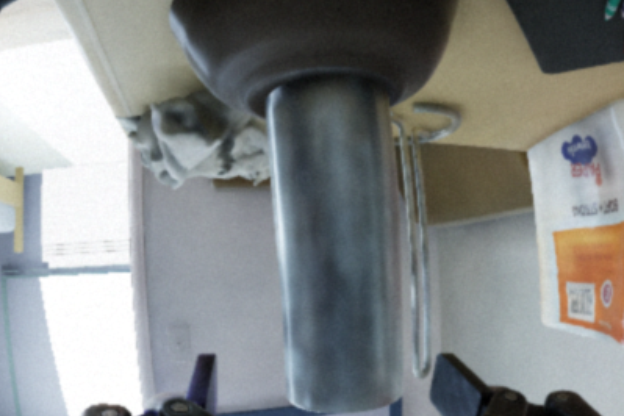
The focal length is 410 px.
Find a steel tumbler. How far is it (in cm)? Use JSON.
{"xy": [324, 366], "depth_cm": 21.7}
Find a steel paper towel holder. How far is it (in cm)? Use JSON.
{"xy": [427, 341], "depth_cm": 47.5}
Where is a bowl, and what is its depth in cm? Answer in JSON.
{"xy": [265, 8], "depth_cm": 18.2}
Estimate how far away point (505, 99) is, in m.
0.380
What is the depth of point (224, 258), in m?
1.274
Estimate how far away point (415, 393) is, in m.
1.349
